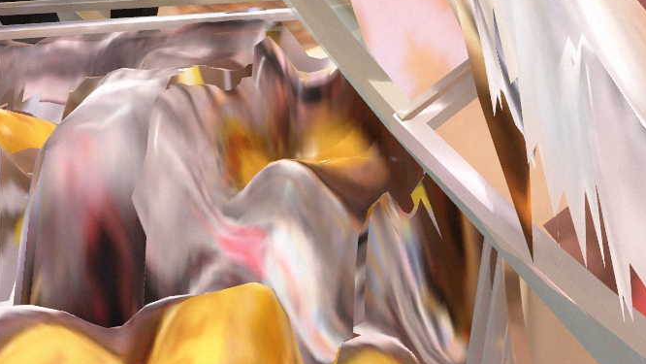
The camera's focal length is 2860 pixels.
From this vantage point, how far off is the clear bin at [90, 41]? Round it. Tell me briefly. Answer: 0.63 metres or so.
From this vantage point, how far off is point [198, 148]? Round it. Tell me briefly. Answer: 0.57 metres or so.
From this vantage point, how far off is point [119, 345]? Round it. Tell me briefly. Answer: 0.54 metres or so.
